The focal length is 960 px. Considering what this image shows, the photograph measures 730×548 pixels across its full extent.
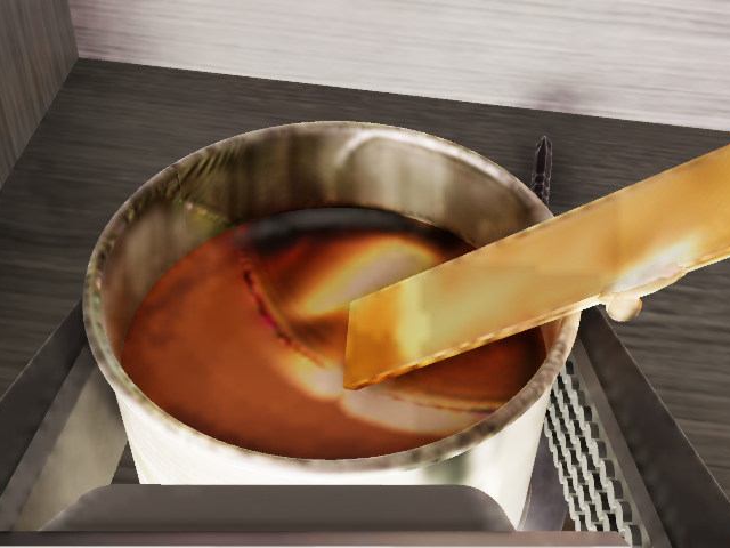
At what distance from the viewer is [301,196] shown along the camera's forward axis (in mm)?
165

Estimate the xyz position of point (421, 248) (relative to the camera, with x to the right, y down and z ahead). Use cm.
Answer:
(1.0, -0.4, 16.4)

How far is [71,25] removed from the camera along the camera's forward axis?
358mm

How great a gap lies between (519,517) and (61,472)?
7.3 cm

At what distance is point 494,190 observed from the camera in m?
0.150

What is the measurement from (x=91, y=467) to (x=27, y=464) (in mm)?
20

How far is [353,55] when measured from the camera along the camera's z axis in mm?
354

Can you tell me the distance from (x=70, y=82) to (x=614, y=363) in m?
0.280

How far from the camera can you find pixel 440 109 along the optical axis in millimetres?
358

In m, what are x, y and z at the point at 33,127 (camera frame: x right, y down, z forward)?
(-0.115, -0.051, 0.335)

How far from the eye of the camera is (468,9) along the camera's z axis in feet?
1.098

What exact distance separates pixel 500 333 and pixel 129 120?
0.804 feet

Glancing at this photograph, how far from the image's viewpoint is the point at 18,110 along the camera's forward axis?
321 mm

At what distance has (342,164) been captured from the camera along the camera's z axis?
16.1cm

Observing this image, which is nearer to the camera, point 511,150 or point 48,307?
point 48,307

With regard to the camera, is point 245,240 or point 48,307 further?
point 48,307
